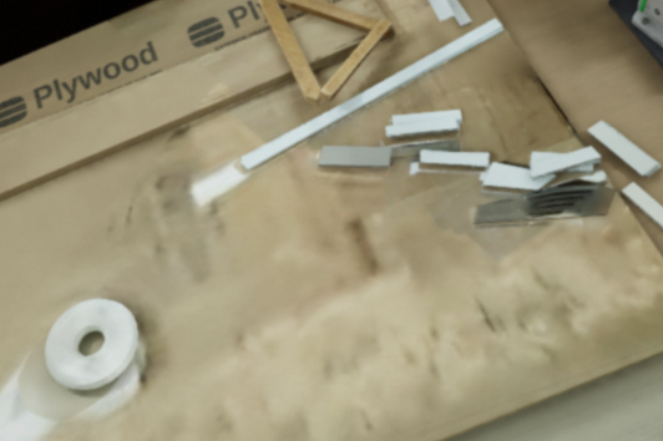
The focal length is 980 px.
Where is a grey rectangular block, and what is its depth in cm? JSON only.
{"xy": [345, 152], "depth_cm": 183.1}
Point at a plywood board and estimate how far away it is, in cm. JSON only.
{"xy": [109, 118], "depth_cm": 198.6}
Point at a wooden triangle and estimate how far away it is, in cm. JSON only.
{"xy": [305, 4], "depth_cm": 203.3}
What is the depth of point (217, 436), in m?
1.579
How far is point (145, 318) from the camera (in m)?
1.732
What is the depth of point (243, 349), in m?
1.657
